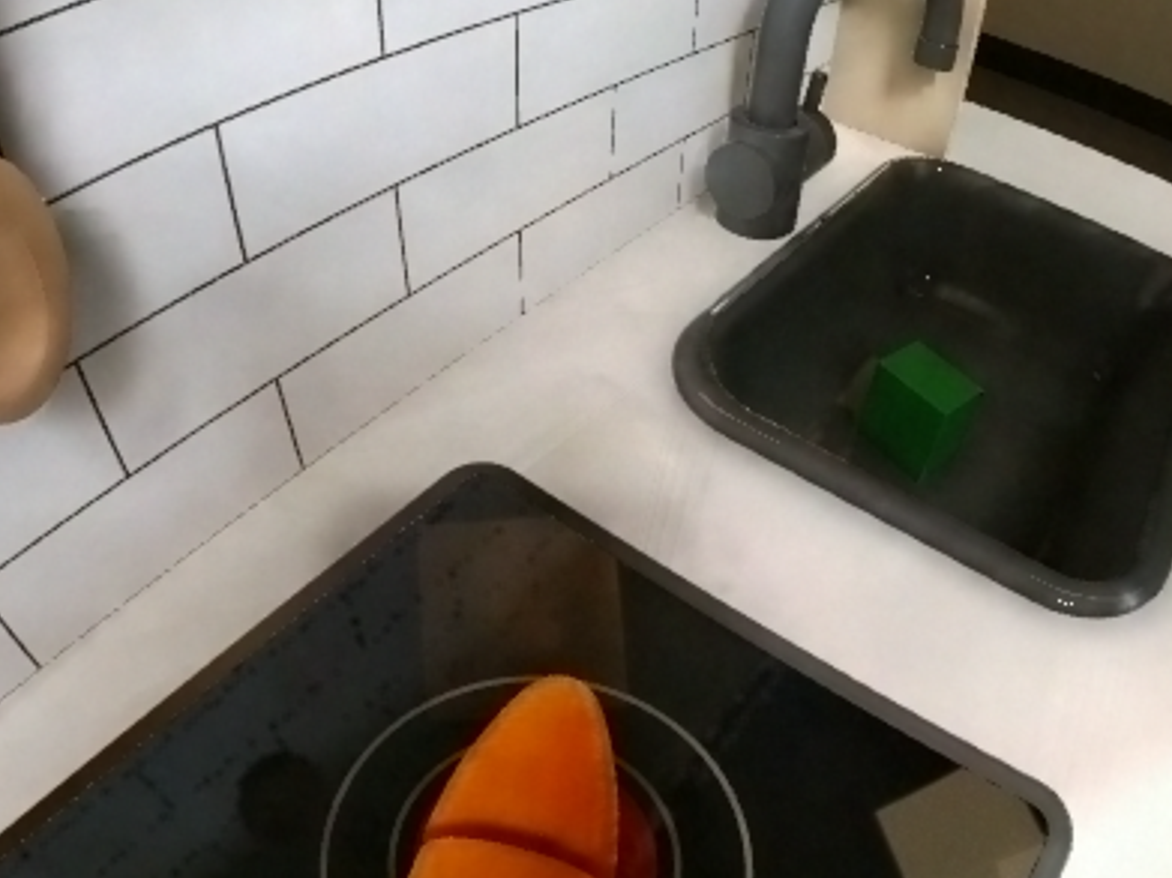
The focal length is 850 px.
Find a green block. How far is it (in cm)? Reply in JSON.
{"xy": [942, 400], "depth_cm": 30.9}
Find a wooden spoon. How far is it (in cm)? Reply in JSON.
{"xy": [4, 343], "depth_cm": 12.3}
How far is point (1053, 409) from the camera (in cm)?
36.6
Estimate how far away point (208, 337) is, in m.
0.193
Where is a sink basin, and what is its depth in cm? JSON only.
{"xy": [999, 295], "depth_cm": 41.0}
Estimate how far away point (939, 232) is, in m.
0.417
